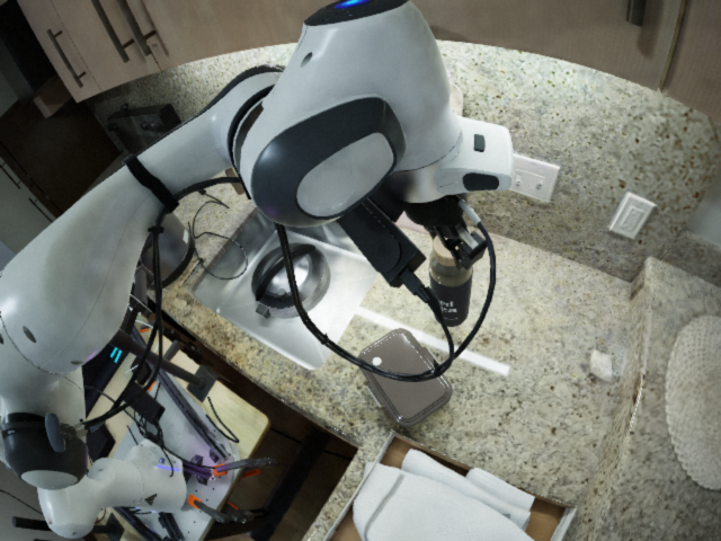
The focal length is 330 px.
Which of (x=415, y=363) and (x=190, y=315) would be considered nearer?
(x=415, y=363)

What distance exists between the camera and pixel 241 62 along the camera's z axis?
2.369 feet

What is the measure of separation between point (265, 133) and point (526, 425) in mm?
662

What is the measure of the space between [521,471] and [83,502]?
81.2 centimetres

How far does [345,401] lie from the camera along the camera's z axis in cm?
65.0

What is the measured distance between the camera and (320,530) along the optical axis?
0.501 m

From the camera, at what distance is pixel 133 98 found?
114.0 centimetres

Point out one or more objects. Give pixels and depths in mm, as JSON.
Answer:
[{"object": "cabinet door", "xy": [89, 87], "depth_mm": 600}, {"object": "white towels", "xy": [500, 496], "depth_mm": 440}, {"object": "tissue", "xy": [601, 372], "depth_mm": 547}]

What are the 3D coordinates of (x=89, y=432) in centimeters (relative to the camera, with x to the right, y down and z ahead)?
(-24.3, 14.5, 19.5)

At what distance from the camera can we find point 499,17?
18.1 cm

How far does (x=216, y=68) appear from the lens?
77.6cm

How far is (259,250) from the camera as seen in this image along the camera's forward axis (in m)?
1.128

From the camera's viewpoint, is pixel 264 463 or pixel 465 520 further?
pixel 264 463

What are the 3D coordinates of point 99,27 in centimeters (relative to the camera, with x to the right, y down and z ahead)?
(-52.3, -48.7, 37.1)

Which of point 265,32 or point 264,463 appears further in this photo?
point 264,463

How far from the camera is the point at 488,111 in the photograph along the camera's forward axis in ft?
1.777

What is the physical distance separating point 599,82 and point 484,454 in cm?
70.0

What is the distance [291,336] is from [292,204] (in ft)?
2.559
